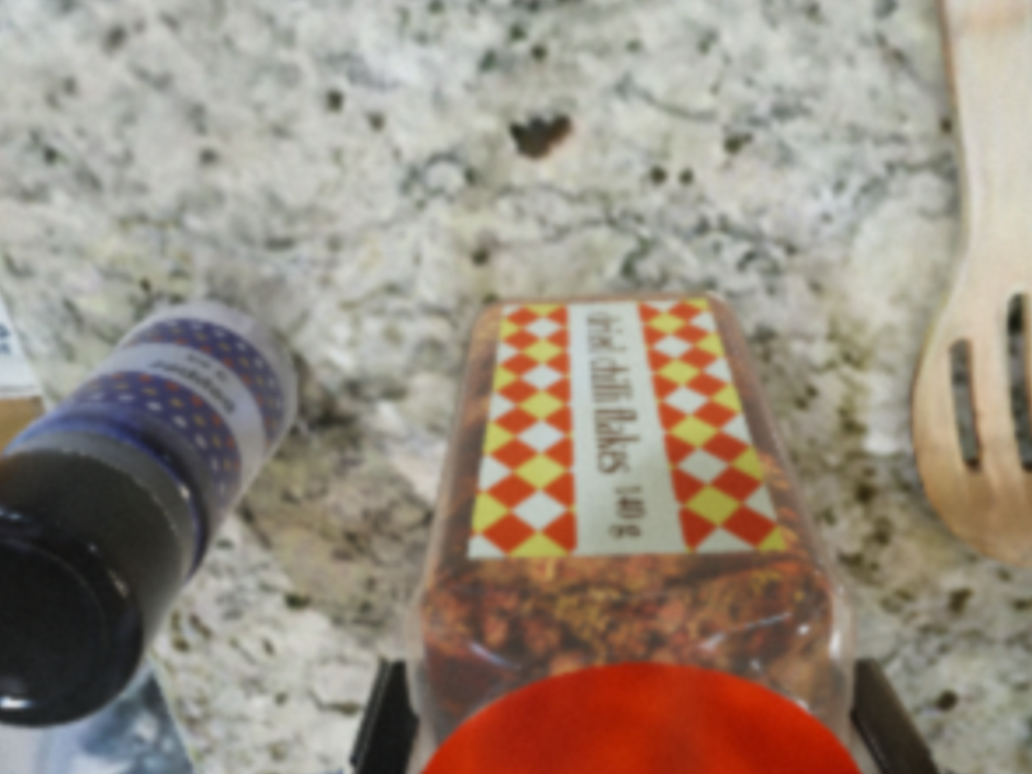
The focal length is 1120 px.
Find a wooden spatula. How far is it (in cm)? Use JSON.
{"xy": [1005, 124], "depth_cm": 25.4}
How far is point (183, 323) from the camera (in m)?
0.263
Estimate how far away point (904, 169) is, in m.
0.267
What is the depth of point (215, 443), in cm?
23.0
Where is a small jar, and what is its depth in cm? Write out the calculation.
Location: (232, 379)
Opposite edges: (98, 366), (254, 478)
Apparent span = √((254 − 98)² + (478 − 366)²) = 192 px
Actual span ≈ 4.1 cm
Distance from the camera = focal length × actual span / apparent span = 1120 × 4.1 / 192 = 23.9 cm
